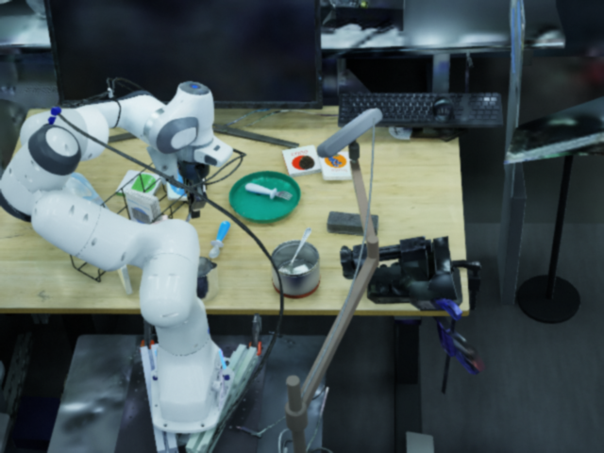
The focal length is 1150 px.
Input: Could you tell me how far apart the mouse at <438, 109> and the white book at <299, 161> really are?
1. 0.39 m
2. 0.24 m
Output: 1.
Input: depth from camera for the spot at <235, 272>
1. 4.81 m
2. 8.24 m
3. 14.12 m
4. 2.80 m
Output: 4.
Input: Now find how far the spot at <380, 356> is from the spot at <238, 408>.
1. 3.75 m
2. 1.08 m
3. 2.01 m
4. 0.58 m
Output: 2.
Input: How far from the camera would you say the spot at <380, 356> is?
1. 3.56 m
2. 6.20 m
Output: 1.
